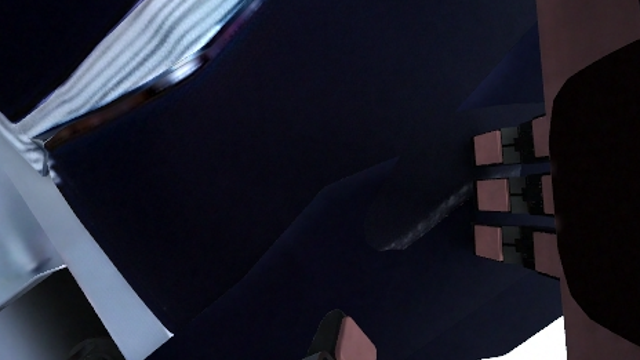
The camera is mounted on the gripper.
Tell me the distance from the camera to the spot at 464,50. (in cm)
18.2 cm
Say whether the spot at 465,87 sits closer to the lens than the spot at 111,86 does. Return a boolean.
false
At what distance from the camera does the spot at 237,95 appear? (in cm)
16.9 cm
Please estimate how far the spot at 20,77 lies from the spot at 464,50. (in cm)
33.3 cm
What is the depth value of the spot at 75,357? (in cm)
56.3 cm
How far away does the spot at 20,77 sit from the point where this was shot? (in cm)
15.1 cm
